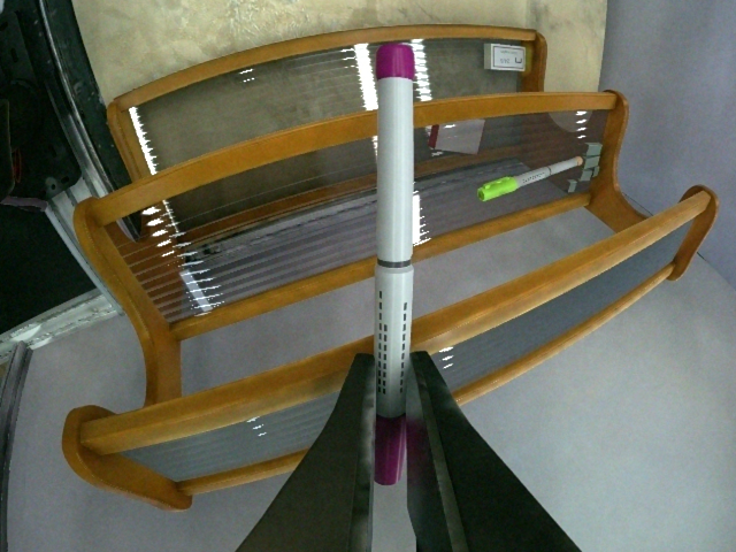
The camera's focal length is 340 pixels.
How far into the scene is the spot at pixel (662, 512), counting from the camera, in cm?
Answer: 15.9
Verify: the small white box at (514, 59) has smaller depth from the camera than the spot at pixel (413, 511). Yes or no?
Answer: no
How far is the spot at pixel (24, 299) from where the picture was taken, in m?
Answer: 0.307
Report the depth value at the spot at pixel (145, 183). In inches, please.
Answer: 6.7
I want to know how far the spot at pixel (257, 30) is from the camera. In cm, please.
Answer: 25.4
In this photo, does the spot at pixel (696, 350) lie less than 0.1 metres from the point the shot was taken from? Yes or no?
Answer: no
